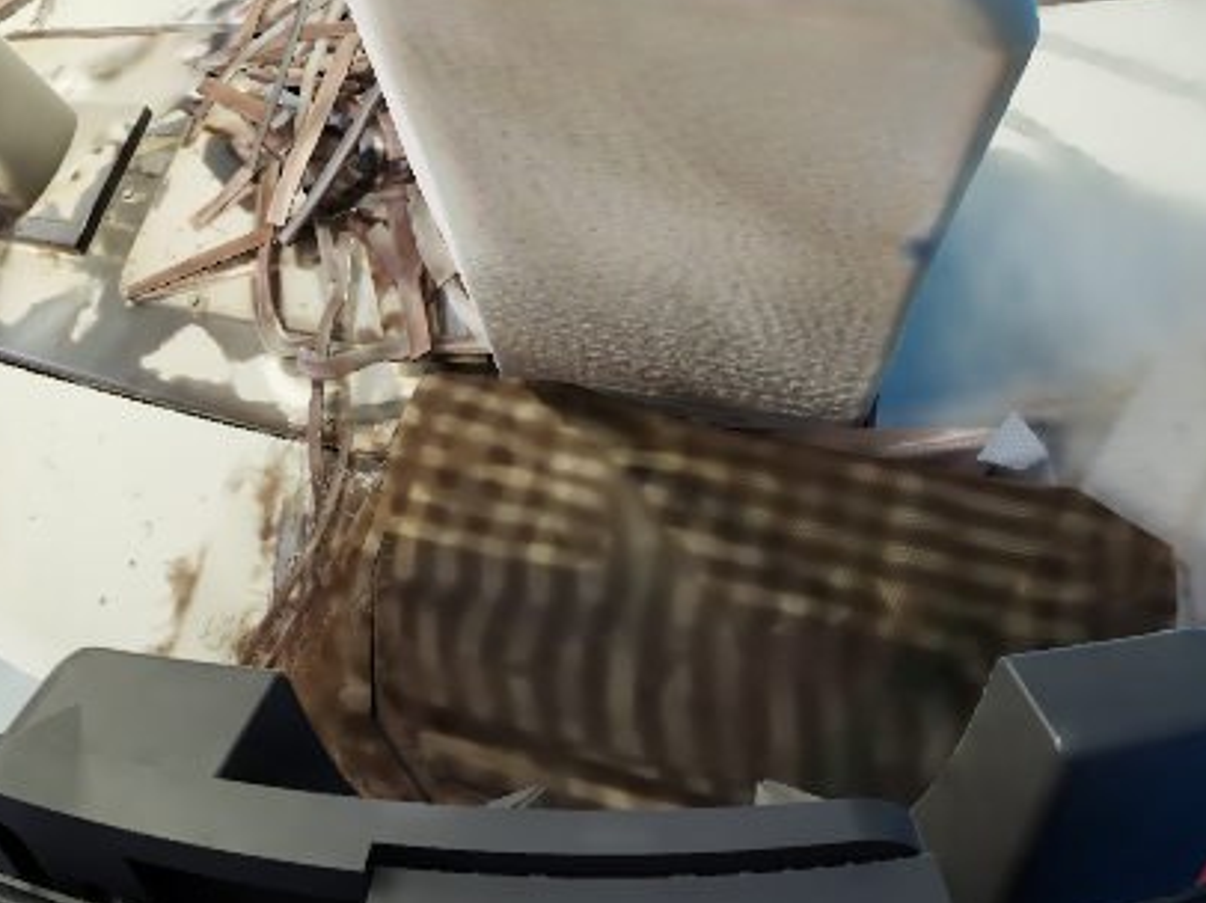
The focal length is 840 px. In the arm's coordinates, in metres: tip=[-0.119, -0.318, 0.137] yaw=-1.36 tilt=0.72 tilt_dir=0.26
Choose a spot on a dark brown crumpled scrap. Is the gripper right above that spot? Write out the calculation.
Dark brown crumpled scrap: pixel (322, 628)
Spot straight below the gripper: (666, 762)
Error right in the picture: about -0.105 m
Error up in the picture: about 0.038 m
Picture right, in the arm's axes = (cos(yaw), sin(yaw)) = (cos(-1.36), sin(-1.36)) = (0.209, -0.978)
Picture up, in the arm's axes = (-sin(yaw), cos(yaw)) = (0.978, 0.209)
Move = error right * picture right + error up * picture up = -0.105 * (0.209, -0.978) + 0.038 * (0.978, 0.209) = (0.015, 0.111) m
Goal = tip + move = (-0.119, -0.318) + (0.015, 0.111) = (-0.104, -0.207) m
Distance to move = sqrt(0.015^2 + 0.111^2) = 0.112 m
Lined up (within 0.02 m)? 0.112 >= 0.02, so no
